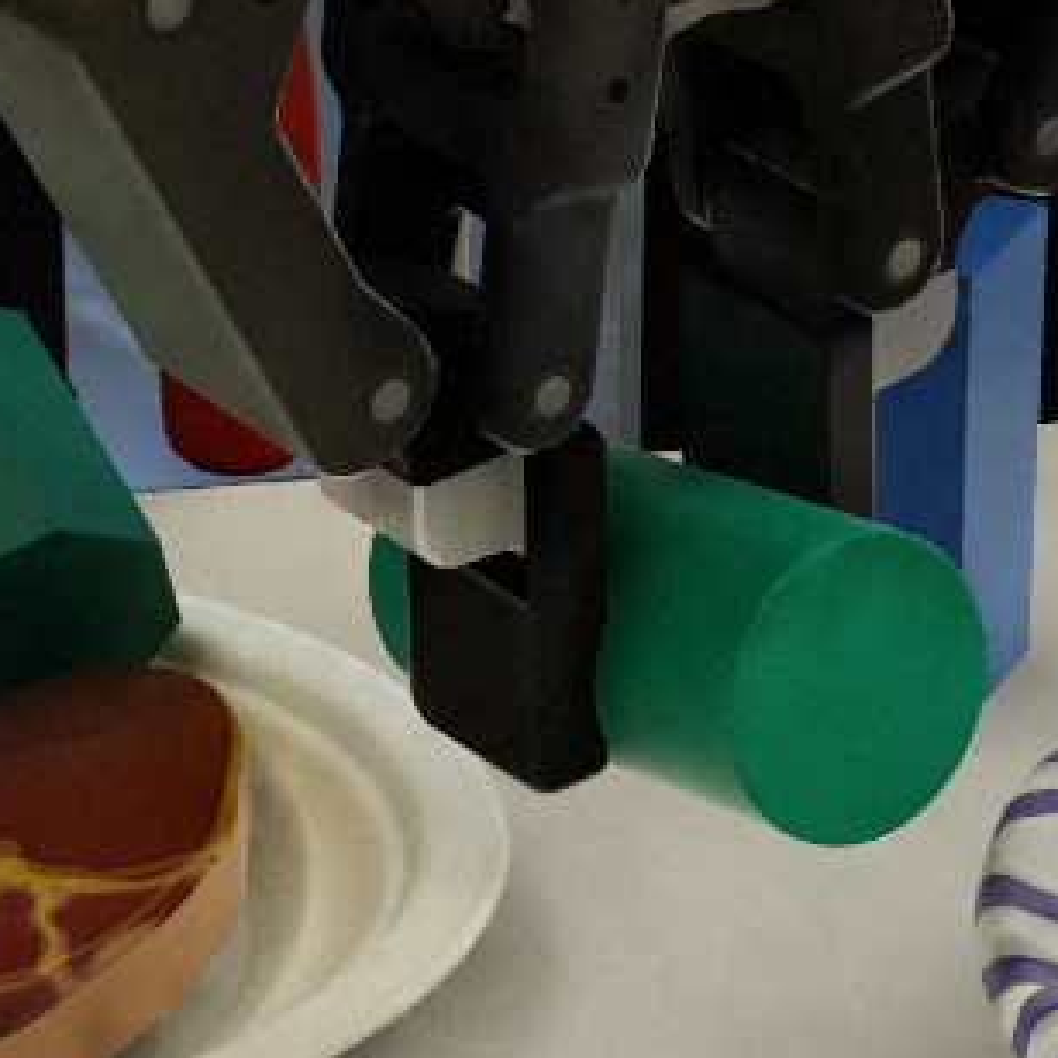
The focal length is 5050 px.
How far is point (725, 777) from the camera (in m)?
0.45
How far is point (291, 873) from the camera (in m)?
0.56
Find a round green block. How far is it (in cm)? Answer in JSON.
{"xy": [739, 635], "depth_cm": 44.5}
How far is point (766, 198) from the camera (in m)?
0.47
